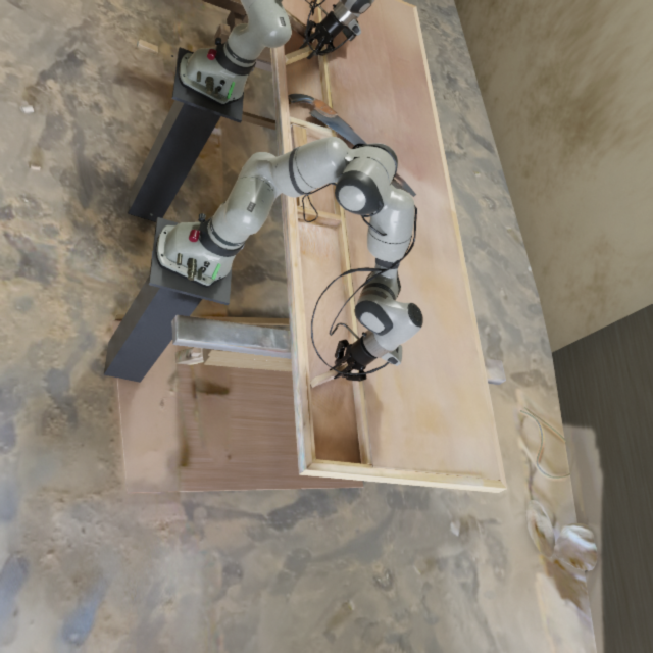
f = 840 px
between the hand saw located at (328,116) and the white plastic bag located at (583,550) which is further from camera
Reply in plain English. The white plastic bag, it's more distant.
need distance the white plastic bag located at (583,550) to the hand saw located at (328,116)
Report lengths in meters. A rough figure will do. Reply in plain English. About 2.1 metres apart.
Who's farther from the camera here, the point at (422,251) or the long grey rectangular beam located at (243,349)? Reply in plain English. The point at (422,251) is further away.
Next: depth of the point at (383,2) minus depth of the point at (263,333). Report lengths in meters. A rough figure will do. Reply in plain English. It's 1.0 metres farther away.
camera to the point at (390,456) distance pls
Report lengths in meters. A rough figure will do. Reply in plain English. About 2.4 metres from the camera.
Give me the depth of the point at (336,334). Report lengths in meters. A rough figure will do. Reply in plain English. It's about 2.6 metres away.
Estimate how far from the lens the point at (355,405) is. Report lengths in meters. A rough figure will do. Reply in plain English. That's 2.5 metres.
